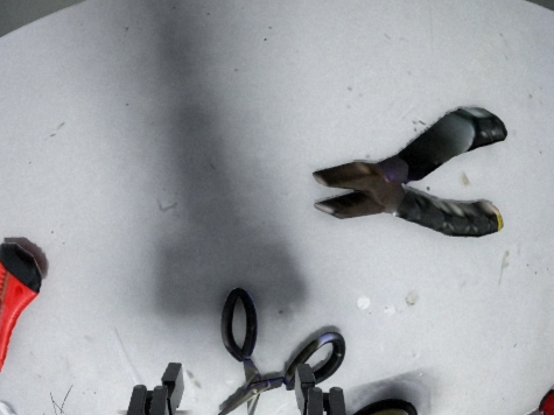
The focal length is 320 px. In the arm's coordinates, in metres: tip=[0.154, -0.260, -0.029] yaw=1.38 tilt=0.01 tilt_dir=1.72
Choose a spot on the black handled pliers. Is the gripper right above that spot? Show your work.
Black handled pliers: at (471, 120)
Going straight down, the gripper lands at: (240, 339)
Error right in the picture ≈ 0.168 m
Error up in the picture ≈ 0.158 m
Picture right, in the arm's axes = (cos(yaw), sin(yaw)) = (cos(1.38), sin(1.38)) = (0.190, 0.982)
Picture up, in the arm's axes = (-sin(yaw), cos(yaw)) = (-0.982, 0.190)
Move = error right × picture right + error up × picture up = 0.168 × (0.190, 0.982) + 0.158 × (-0.982, 0.190) = (-0.123, 0.195) m
Goal = tip + move = (0.154, -0.260) + (-0.123, 0.195) = (0.031, -0.065) m
Distance to move = √((-0.123)² + 0.195²) = 0.231 m
Lined up (within 0.02 m)? 0.231 ≥ 0.02, so no
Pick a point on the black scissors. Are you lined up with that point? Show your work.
Black scissors: at (252, 382)
Going straight down, the gripper lands at: (240, 339)
Error right in the picture ≈ 0.009 m
Error up in the picture ≈ -0.034 m
Picture right, in the arm's axes = (cos(yaw), sin(yaw)) = (cos(1.38), sin(1.38)) = (0.190, 0.982)
Picture up, in the arm's axes = (-sin(yaw), cos(yaw)) = (-0.982, 0.190)
Move = error right × picture right + error up × picture up = 0.009 × (0.190, 0.982) + (-0.034) × (-0.982, 0.190) = (0.035, 0.002) m
Goal = tip + move = (0.154, -0.260) + (0.035, 0.002) = (0.189, -0.258) m
Distance to move = √(0.035² + 0.002²) = 0.035 m
Lined up (within 0.02 m)? 0.035 ≥ 0.02, so no
